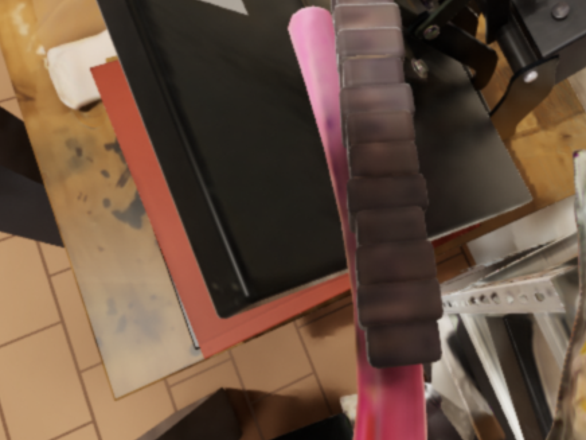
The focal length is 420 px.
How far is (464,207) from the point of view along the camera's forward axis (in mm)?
300

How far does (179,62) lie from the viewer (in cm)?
19.1

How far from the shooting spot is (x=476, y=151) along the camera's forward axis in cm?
36.7

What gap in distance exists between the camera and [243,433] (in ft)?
4.014

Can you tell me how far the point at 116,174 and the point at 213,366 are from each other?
0.807 metres

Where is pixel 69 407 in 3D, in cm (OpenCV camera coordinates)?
(-57.2, 49.8, 127.4)

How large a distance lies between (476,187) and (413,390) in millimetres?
302

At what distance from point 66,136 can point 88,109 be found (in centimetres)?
4.5

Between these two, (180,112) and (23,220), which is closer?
(180,112)

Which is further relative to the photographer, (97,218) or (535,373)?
(97,218)

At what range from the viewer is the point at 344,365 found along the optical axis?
1.240 metres

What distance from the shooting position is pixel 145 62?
0.617 ft

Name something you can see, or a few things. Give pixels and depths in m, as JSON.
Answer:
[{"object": "brush", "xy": [397, 265], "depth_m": 0.061}]

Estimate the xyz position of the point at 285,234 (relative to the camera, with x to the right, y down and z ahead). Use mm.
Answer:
(-1, 6, 183)

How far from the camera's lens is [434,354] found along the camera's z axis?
5.8 cm

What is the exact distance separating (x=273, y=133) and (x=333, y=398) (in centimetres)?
116.9

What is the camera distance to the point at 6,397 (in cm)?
129.2

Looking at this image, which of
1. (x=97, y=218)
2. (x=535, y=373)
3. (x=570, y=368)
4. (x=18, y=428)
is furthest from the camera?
(x=18, y=428)
